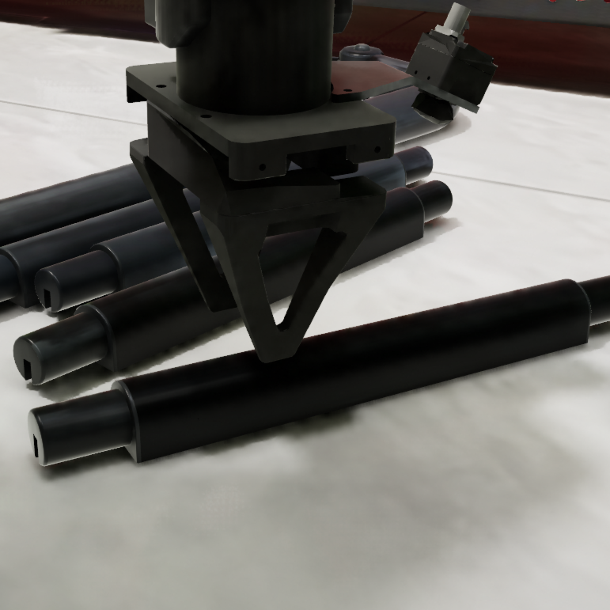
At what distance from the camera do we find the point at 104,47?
1035mm

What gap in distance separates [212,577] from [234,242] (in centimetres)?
11.2

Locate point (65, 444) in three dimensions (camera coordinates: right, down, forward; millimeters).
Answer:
(-87, 50, 396)

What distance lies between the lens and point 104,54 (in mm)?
1009

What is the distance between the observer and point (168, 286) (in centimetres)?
49.4

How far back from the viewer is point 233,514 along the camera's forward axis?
387 millimetres

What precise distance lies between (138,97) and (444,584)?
21.8 centimetres

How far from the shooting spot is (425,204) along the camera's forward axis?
0.626m

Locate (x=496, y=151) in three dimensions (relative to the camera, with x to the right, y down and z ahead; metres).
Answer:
(0.140, -0.112, 0.787)

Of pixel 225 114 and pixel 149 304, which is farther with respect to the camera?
pixel 149 304

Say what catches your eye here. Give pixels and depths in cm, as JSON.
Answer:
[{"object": "metal shelving rack", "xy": [589, 17], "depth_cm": 90.0}, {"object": "black support pole", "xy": [259, 388], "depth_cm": 42.8}]

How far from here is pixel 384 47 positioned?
42.79 inches

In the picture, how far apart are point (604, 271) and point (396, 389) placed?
19.1cm

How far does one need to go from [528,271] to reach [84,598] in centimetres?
33.1

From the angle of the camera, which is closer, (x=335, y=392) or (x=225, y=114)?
(x=225, y=114)

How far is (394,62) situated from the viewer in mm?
880

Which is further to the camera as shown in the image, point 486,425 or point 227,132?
point 486,425

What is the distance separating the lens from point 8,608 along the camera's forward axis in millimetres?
341
